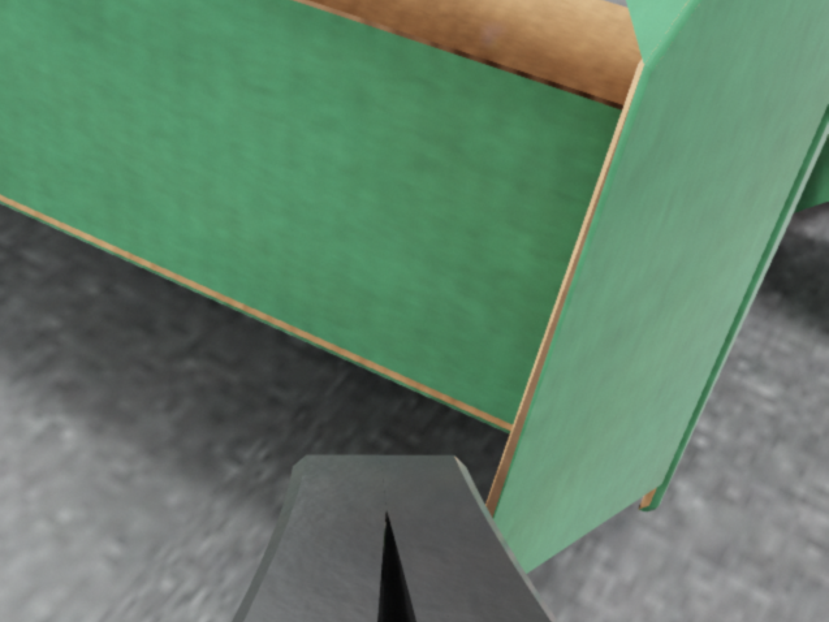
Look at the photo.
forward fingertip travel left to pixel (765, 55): 3 centimetres
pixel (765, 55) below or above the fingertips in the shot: above
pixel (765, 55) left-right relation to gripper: right
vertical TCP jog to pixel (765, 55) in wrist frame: up by 3 centimetres
